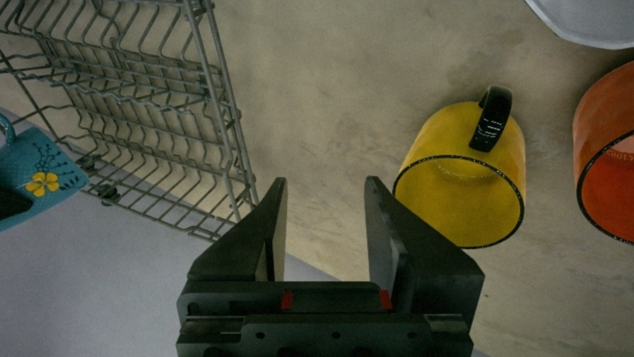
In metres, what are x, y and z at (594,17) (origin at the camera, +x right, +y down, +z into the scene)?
(0.117, -0.068, 0.148)

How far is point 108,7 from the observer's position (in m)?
0.400

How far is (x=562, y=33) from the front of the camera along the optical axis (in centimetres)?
13.8

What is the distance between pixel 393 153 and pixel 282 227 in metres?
0.222

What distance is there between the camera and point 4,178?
0.343m

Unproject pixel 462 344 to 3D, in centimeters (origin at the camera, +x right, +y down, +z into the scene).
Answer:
(3.9, 4.4, 9.3)

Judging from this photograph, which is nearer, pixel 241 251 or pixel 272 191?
pixel 241 251

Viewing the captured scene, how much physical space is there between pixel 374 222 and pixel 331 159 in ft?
0.805

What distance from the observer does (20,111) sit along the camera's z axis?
681 millimetres

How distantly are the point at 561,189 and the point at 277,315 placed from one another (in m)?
0.302

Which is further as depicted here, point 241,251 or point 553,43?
point 553,43

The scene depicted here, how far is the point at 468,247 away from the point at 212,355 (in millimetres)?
229

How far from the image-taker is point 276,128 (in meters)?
0.402

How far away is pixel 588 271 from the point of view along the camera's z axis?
33.8cm

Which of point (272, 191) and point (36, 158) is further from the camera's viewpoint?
point (36, 158)

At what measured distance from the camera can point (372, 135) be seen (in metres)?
0.350

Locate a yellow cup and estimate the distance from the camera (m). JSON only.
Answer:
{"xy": [479, 153], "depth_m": 0.224}

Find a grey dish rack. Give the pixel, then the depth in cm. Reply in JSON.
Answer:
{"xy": [106, 198], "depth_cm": 51.1}

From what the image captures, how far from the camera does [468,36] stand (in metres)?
0.258

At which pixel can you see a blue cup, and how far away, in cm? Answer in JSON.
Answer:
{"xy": [23, 154], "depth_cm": 35.2}
